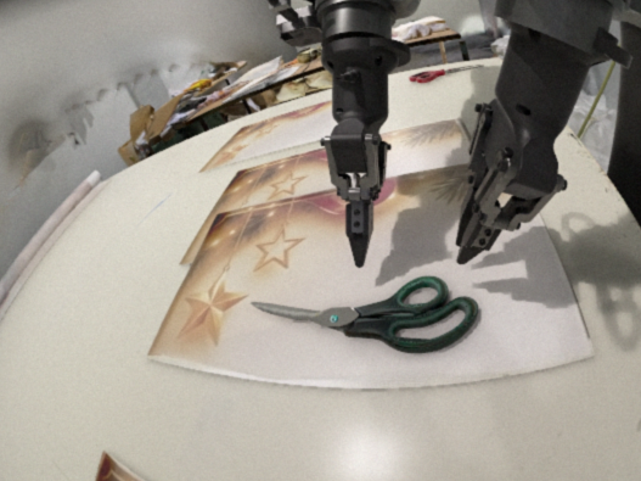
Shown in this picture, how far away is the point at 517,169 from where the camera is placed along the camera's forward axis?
0.401 ft

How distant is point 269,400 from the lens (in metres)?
0.25

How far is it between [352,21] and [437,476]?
0.34m

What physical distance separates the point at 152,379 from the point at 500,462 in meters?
0.38

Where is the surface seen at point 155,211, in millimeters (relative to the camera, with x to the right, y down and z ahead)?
(-446, -71, 718)

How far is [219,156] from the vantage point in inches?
31.69

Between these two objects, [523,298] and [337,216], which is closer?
[523,298]

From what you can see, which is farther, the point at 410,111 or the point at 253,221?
the point at 410,111

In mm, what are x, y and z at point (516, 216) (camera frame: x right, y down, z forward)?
(117, -13, 152)

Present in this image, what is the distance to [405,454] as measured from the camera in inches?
6.84

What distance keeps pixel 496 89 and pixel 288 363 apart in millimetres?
274

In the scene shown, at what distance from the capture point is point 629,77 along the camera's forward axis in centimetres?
19.1

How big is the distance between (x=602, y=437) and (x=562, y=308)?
0.386ft

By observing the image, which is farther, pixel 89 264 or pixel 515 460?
pixel 89 264

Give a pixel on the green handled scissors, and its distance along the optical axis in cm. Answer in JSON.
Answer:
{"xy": [374, 322], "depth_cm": 25.1}

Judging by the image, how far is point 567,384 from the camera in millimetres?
151

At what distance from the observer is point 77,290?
0.60m

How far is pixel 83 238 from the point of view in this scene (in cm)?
91.1
